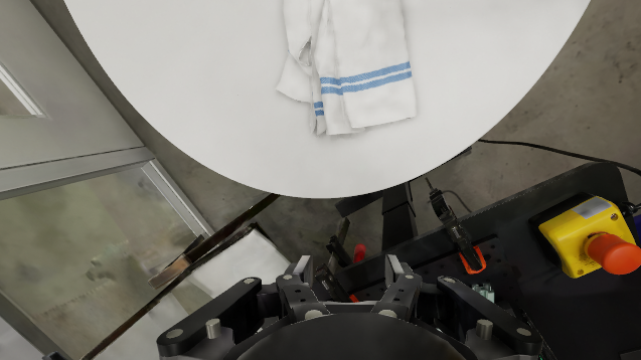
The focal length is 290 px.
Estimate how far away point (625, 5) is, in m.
0.932
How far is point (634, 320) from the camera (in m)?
0.436
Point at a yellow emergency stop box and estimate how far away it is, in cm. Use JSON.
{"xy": [565, 230], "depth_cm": 34.5}
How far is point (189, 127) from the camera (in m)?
0.571
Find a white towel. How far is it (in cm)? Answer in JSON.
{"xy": [321, 67], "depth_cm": 46.1}
